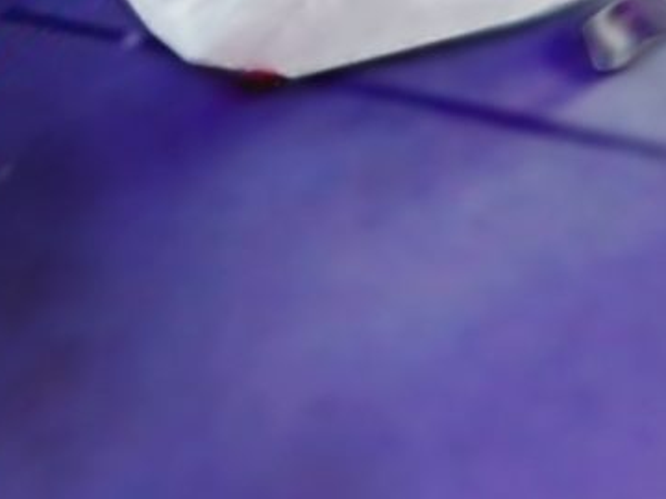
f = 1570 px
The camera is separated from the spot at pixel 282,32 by 105.4 cm.
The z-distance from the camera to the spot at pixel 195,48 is 105.7 cm.
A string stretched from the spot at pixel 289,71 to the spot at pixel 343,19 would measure 5.0 cm.
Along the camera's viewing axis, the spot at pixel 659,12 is 108.2 cm out.
